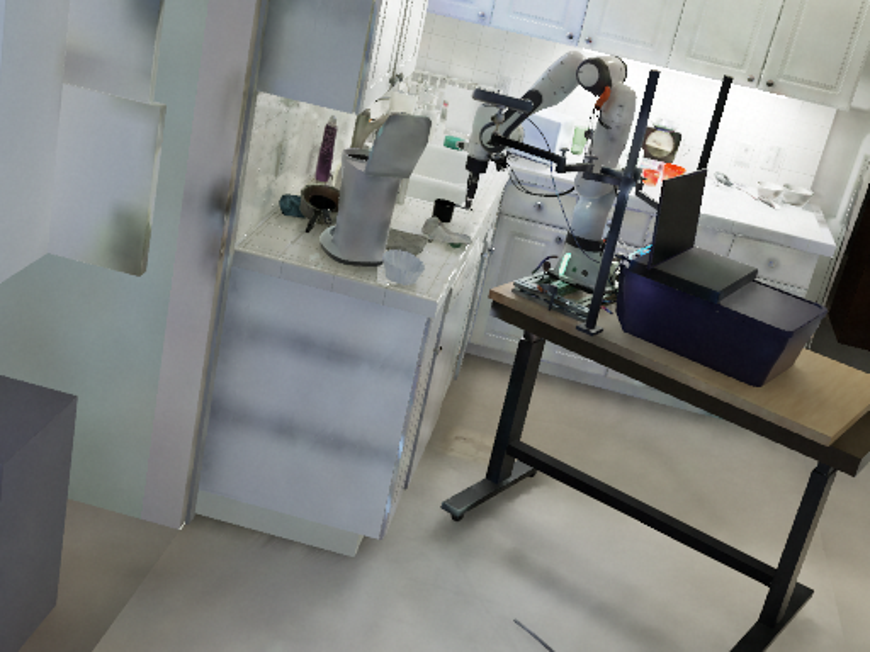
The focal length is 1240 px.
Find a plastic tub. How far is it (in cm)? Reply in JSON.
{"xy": [757, 314], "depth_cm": 358.9}
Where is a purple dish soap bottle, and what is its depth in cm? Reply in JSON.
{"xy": [328, 136], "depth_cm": 429.6}
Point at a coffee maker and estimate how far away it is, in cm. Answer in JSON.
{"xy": [364, 182], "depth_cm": 354.6}
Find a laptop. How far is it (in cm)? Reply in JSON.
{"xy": [694, 265], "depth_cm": 375.9}
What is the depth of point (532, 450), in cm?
430.8
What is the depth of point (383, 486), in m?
3.80
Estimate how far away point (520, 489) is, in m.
4.53
